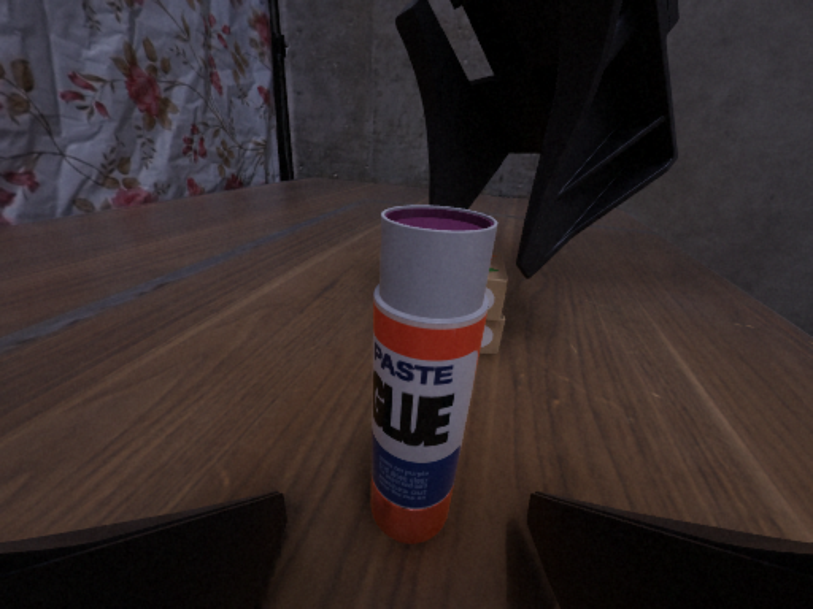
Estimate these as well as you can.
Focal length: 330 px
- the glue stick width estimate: 0.024 m
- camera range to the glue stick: 0.066 m
